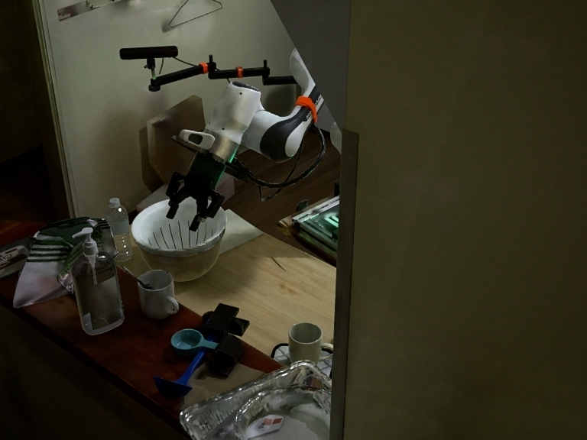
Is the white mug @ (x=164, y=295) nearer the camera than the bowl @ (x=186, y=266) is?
yes
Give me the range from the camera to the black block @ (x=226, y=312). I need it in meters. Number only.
1.91
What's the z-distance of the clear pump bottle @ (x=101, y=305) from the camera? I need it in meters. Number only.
1.87
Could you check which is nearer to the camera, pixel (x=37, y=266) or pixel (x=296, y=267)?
pixel (x=37, y=266)
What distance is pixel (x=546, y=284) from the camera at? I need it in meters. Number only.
1.02
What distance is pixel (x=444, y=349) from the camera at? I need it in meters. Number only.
1.19
